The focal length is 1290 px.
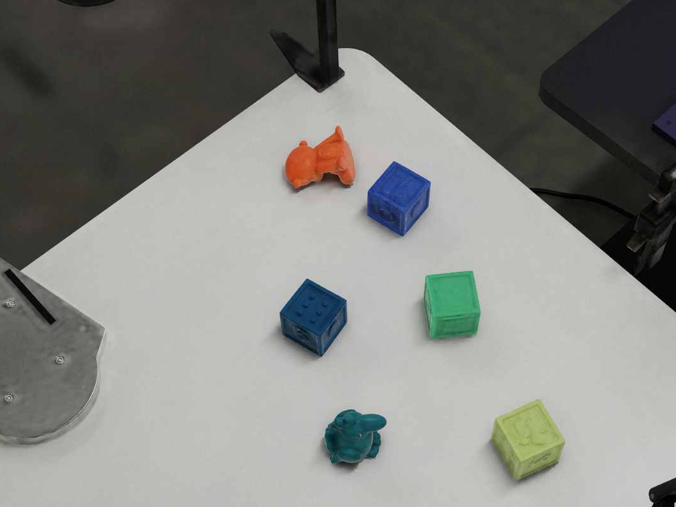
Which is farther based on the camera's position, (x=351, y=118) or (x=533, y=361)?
(x=351, y=118)

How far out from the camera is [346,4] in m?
2.584

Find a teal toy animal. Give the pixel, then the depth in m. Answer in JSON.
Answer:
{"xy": [353, 427], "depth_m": 1.343}

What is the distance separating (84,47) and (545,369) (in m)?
1.420

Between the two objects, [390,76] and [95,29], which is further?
[95,29]

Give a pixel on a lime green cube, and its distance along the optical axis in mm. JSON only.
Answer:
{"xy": [520, 429], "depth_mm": 1350}

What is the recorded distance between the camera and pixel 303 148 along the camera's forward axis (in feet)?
5.132

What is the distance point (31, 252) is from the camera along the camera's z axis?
2.296 metres

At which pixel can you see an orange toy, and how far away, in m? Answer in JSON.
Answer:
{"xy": [297, 171], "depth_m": 1.551}

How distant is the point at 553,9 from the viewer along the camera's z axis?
2569mm

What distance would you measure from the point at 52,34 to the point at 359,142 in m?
1.159

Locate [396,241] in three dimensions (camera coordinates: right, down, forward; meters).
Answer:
(0.070, -0.015, 1.533)

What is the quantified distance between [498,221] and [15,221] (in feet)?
3.628

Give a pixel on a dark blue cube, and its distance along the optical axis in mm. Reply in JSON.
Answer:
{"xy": [305, 321], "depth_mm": 1419}

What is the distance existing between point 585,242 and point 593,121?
146 mm

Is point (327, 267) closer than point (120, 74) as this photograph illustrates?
Yes

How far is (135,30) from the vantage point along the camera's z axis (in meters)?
2.557

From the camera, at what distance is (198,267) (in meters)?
1.517

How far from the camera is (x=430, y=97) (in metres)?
2.462

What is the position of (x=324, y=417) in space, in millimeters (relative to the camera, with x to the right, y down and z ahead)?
(-15, 180, 1418)

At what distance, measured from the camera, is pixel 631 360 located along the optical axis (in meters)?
1.449
